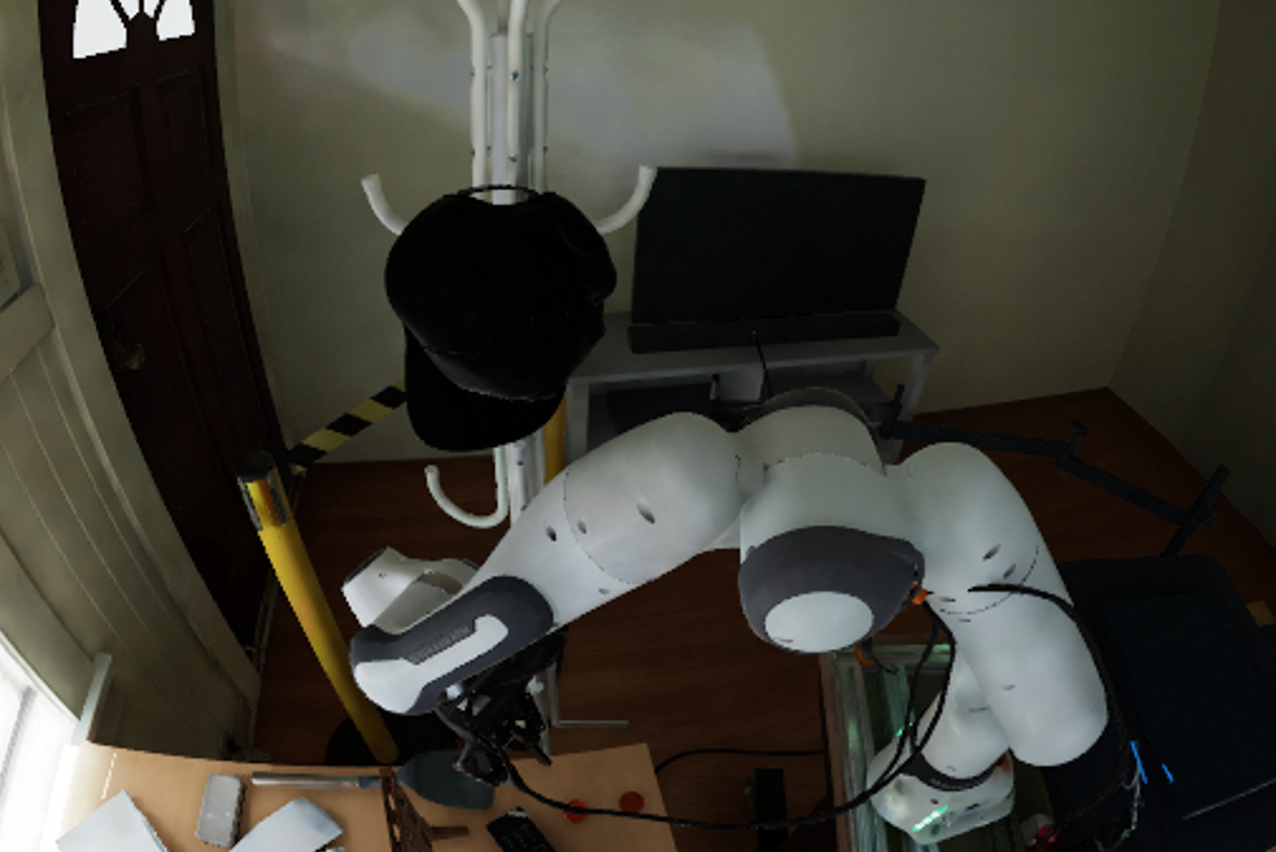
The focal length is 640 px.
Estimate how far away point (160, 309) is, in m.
1.197
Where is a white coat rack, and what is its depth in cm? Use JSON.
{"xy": [524, 66], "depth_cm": 53.5}
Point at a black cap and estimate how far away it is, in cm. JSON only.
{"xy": [526, 271], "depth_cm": 47.5}
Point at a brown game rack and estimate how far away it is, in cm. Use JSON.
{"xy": [397, 815], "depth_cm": 46.1}
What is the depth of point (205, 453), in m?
1.409
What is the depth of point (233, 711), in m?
1.251
